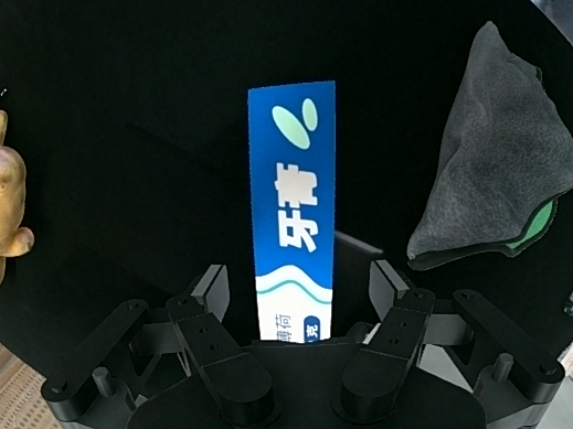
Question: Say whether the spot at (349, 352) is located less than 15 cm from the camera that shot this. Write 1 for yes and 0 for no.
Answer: 1

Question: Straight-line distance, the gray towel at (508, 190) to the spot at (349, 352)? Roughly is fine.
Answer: 22 cm

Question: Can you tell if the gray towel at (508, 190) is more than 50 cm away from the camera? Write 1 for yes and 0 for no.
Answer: 0

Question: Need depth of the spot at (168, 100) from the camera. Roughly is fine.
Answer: 20 cm

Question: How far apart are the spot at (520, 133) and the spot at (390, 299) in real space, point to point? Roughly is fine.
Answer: 19 cm

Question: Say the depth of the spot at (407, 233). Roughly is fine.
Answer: 23 cm

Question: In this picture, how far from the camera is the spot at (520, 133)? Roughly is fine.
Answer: 18 cm

